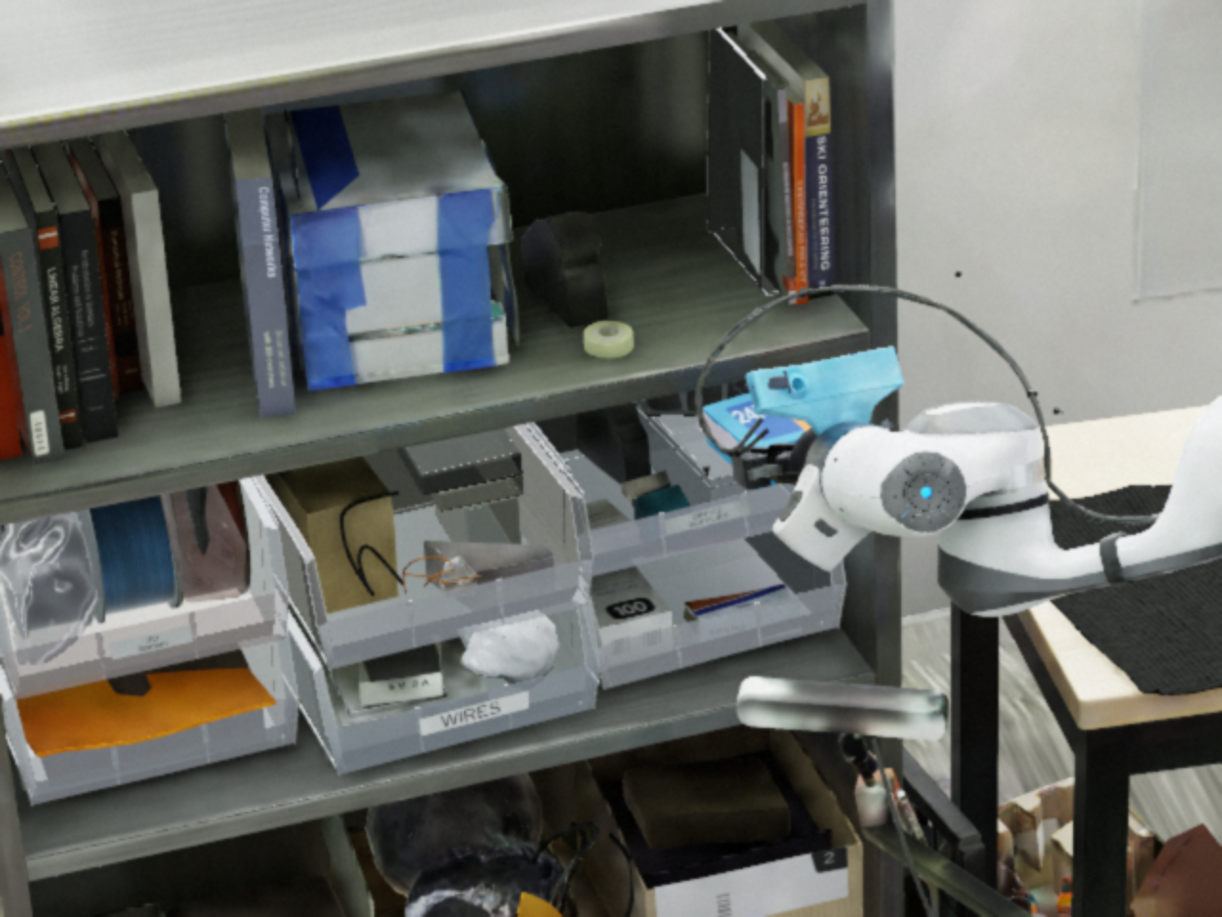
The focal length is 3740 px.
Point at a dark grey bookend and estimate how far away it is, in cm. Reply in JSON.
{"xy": [741, 92], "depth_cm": 359.8}
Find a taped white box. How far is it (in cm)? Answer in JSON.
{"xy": [359, 237], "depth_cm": 345.2}
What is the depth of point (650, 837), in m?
3.98
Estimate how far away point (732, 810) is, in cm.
397.7
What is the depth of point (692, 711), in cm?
370.2
